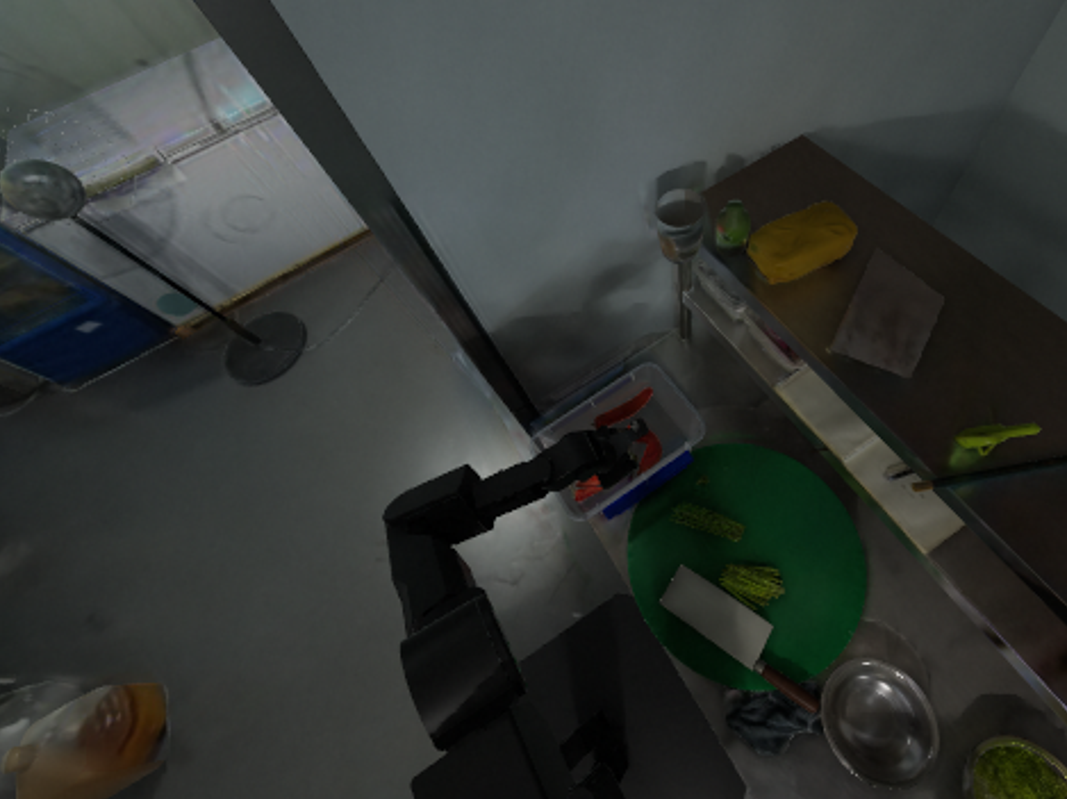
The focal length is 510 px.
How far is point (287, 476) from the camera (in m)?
2.215
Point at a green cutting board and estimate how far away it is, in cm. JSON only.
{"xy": [831, 556], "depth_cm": 100.3}
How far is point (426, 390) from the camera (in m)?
2.328
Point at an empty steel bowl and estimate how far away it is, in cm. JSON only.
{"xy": [867, 725], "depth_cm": 92.3}
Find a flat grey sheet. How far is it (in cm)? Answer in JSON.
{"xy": [890, 317], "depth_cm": 81.1}
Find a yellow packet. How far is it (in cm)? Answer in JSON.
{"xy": [813, 242], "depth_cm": 82.5}
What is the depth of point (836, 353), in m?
0.799
